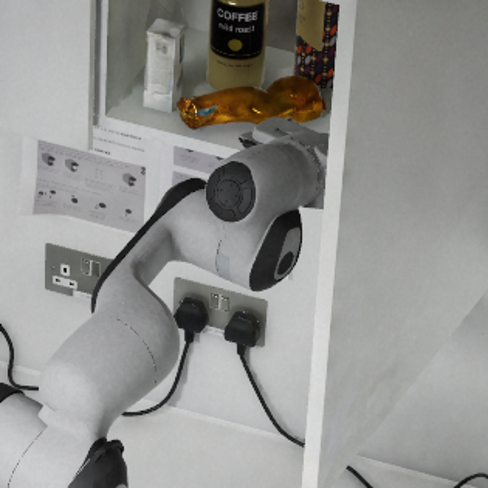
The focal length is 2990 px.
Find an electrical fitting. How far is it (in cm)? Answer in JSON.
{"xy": [219, 299], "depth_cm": 440.5}
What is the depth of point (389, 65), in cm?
316.8
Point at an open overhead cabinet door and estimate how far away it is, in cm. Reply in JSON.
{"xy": [412, 109], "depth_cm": 328.6}
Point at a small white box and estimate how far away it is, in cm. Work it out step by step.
Pixel: (158, 51)
Edge pixels: (145, 53), (182, 57)
Span in the image = sqrt((182 - 145)^2 + (57 - 53)^2) = 37 px
Real span ≈ 5.1 cm
Depth = focal length * real span / span in the image = 2990 * 5.1 / 37 = 412.1 cm
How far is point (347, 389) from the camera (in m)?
3.390
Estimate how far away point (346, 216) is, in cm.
319.3
